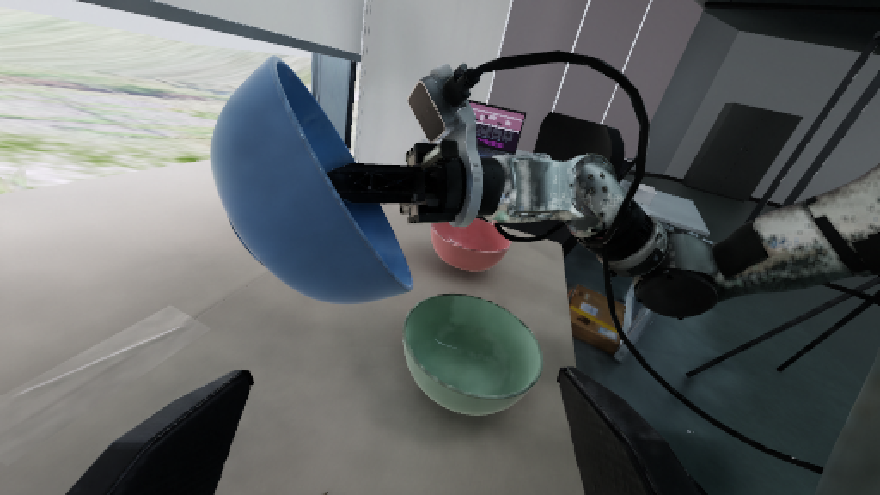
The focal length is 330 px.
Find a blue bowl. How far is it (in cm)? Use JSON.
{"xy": [274, 181], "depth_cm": 11.6}
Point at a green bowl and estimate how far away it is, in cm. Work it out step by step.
Location: (464, 372)
Endpoints: (418, 302), (517, 401)
Size in pixels = sqrt((517 - 418)^2 + (401 - 302)^2) = 140 px
Actual size ≈ 13.1 cm
Distance = focal length * actual size / size in pixels = 330 * 13.1 / 140 = 30.9 cm
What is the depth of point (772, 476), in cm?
120.2
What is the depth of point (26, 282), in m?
0.329
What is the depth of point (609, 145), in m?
0.856
